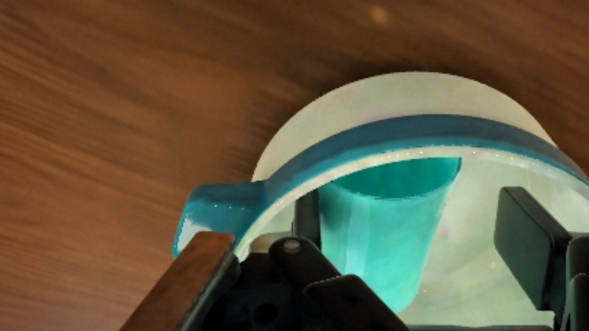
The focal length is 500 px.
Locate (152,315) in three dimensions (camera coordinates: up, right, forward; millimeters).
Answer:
(-27, -26, 91)

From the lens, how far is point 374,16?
0.168 meters

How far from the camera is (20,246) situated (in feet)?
0.769

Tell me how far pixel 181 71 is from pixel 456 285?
0.152 metres

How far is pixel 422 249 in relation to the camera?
168 mm

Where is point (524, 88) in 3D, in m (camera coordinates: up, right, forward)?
(0.027, 0.082, 0.181)

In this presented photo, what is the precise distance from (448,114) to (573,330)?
0.220ft

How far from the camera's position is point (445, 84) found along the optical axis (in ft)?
0.528

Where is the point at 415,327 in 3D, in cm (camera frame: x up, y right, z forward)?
(-3.1, 2.3, 9.8)

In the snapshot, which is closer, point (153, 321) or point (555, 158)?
point (153, 321)

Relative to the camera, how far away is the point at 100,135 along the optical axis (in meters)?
0.198

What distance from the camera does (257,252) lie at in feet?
0.428

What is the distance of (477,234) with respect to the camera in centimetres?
21.5

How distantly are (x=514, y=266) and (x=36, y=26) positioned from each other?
0.175 meters

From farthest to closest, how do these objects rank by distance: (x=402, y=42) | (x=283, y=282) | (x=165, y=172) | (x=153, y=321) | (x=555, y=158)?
(x=165, y=172), (x=402, y=42), (x=555, y=158), (x=283, y=282), (x=153, y=321)

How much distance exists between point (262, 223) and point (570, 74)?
0.397 ft

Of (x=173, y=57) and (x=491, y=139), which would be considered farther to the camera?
(x=173, y=57)

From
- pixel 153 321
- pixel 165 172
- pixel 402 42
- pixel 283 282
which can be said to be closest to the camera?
pixel 153 321

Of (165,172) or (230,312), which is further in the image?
(165,172)

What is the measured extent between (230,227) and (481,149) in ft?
0.241

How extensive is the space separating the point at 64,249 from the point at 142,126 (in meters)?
0.083

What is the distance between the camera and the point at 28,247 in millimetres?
235

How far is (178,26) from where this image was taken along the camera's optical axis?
172mm
